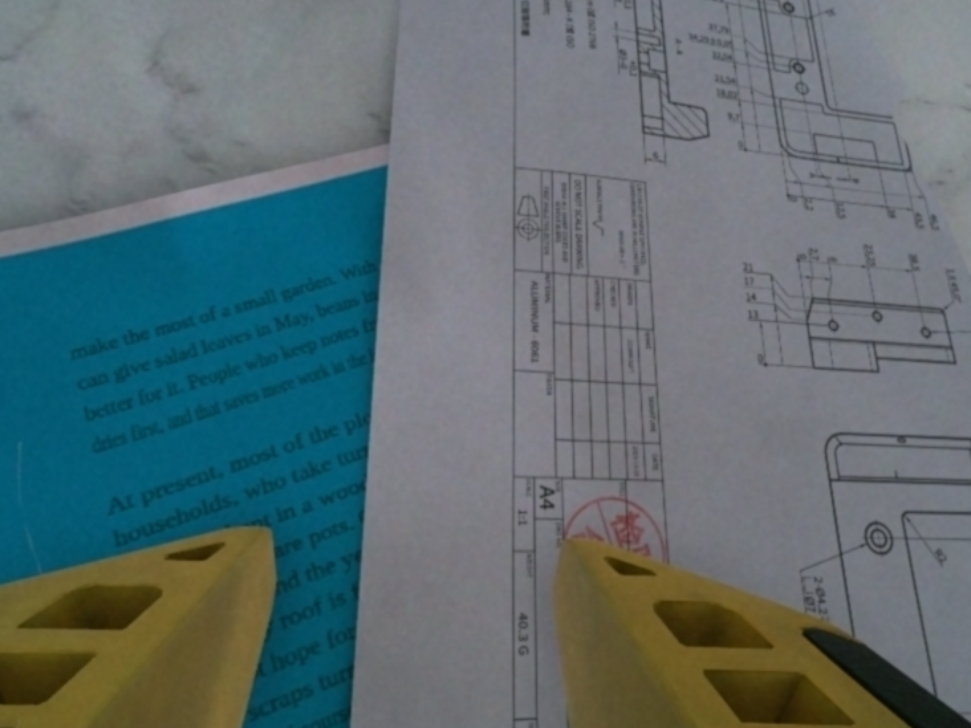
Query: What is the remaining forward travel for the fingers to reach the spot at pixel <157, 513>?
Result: Depth-wise, along the approach, the spot at pixel <157, 513> lies in front of the fingers by 0.018 metres.
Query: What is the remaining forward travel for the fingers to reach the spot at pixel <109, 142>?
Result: Depth-wise, along the approach, the spot at pixel <109, 142> lies in front of the fingers by 0.071 metres.
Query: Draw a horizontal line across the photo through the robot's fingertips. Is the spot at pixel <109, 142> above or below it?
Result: The spot at pixel <109, 142> appears above the robot's fingertips in the photo.
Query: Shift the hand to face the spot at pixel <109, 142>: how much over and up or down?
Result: Lining up the fingers on the spot at pixel <109, 142> means moving them 0.073 metres left and 0.059 metres up.
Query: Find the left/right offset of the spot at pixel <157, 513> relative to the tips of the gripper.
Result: Taken left-right from the claw, the spot at pixel <157, 513> is located 0.053 metres left.
